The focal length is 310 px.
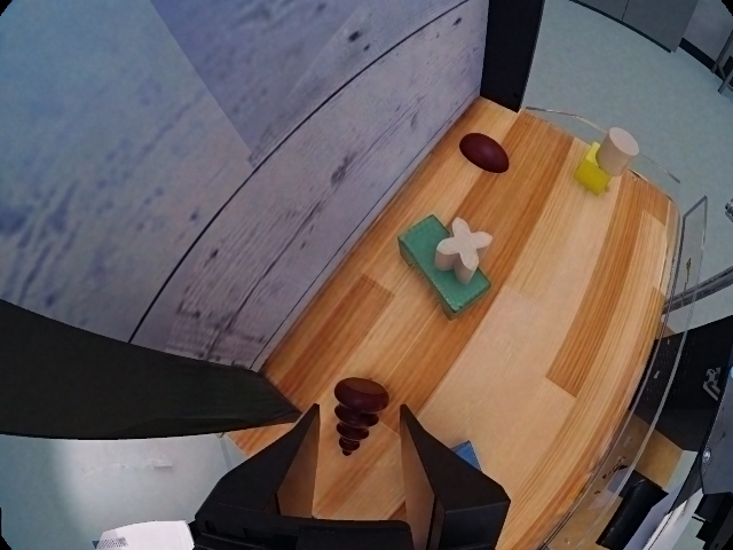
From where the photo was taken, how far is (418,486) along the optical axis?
9.3 centimetres

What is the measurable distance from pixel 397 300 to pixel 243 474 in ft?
0.502

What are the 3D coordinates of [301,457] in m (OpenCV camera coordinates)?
(-0.025, 0.070, 0.103)

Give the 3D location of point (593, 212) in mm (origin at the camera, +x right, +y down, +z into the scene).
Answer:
(191, -52, 207)

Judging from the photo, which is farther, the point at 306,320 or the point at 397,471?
the point at 306,320

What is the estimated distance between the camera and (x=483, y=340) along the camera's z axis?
0.193m

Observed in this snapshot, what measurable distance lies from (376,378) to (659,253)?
265 mm

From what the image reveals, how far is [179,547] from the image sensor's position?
0.661ft

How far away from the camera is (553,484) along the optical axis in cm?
14.9

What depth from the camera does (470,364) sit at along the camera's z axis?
189 millimetres

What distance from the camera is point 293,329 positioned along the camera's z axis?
21.7cm

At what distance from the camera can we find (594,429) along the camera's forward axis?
156 millimetres

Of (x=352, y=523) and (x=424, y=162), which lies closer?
(x=352, y=523)

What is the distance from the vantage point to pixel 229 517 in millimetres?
59

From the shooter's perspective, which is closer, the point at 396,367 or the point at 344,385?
the point at 344,385

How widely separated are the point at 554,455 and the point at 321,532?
7.00 inches

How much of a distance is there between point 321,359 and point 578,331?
7.27 inches
